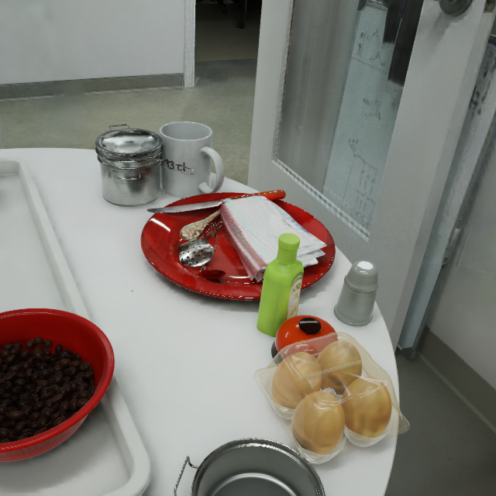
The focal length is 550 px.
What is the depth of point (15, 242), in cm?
72.0
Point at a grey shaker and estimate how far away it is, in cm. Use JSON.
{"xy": [357, 297], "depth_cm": 60.8}
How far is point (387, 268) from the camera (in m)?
1.512
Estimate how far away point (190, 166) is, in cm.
83.2
